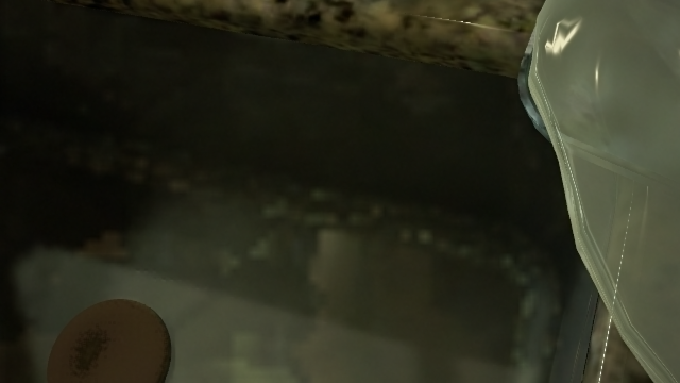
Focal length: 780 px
Input: How far is the surface at (392, 46) from me, looking through this camera? Report lengths in m.
Output: 0.497
Input: Between the surface at (516, 68) and the surface at (201, 26), which is further from where the shot was taken?
Output: surface at (201, 26)
Input: What's the camera's distance to the surface at (296, 19)? Report lengths in m.
Output: 0.510
Input: what is distance of the surface at (412, 14) to the camera
Report lengths in m.
Output: 0.488
Input: How much is the distance from the surface at (313, 37) to the surface at (296, 19)? Report lengths in m.
Output: 0.017
Input: The surface at (313, 37) — depth? Report lengths in m.
Output: 0.517
